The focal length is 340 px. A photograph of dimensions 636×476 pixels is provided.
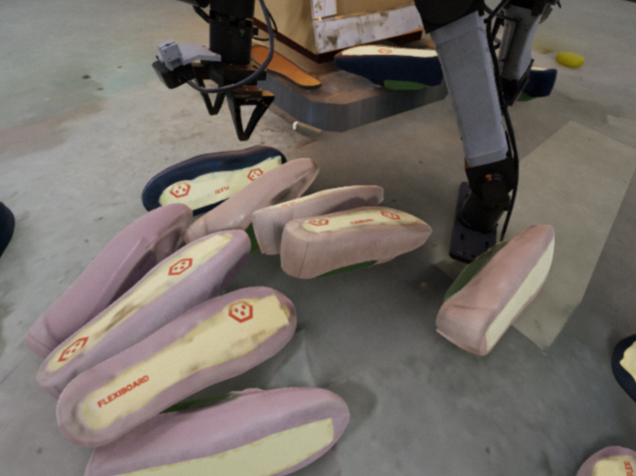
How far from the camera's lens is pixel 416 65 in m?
0.720

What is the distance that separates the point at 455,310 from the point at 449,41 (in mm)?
317

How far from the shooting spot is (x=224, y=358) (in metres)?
0.351

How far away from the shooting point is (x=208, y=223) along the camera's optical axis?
18.37 inches

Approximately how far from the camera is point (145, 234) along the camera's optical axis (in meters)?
0.431

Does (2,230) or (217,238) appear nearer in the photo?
(217,238)

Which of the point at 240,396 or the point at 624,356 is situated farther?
the point at 624,356

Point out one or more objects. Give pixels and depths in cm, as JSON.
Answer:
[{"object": "navy blue shoe", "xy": [386, 71], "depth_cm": 73.4}, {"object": "pink shoe", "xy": [340, 233], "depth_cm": 42.9}, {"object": "lilac shoe", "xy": [200, 338], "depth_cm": 34.8}, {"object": "brown shoe sole", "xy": [280, 69], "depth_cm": 80.1}]

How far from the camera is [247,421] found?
0.297 metres

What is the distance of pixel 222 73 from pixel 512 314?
49.1 cm

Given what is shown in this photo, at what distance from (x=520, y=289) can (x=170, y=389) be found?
1.378ft

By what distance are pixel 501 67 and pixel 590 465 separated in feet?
2.261

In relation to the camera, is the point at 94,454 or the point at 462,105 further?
the point at 462,105

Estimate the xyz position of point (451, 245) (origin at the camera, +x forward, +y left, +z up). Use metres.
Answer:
(0.544, -0.218, -0.012)

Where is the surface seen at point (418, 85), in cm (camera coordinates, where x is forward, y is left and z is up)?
(76.3, -23.1, 34.9)

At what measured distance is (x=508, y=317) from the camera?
1.391 ft

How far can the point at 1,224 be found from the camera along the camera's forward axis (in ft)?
1.606

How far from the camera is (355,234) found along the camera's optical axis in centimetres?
43.7
